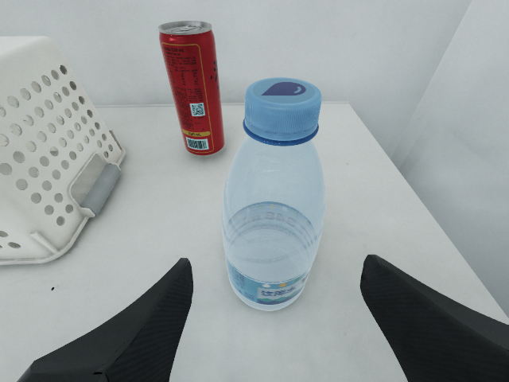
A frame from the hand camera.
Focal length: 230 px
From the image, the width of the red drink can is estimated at 2.1 inches.
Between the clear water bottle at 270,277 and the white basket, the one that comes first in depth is the clear water bottle.
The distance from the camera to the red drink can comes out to 10.5 inches.
